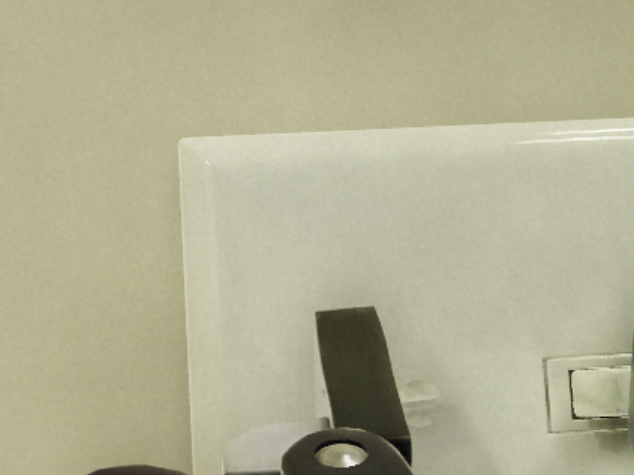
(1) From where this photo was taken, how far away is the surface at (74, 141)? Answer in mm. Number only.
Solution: 195
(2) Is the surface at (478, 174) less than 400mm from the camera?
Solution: yep
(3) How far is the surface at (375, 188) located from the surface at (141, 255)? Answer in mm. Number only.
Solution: 36
